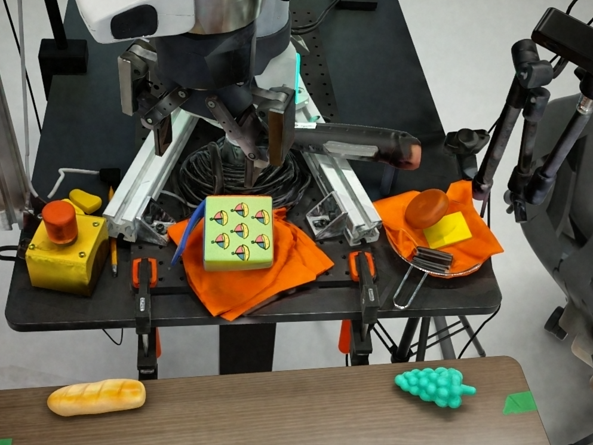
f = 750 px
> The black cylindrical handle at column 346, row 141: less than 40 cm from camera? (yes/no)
No.
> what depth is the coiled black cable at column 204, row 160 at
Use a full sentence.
The z-distance from the camera to the coiled black cable at column 204, row 160 is 98.7 cm.
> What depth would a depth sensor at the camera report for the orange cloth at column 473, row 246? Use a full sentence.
From where the picture was taken, the orange cloth at column 473, row 246 is about 96.8 cm away.
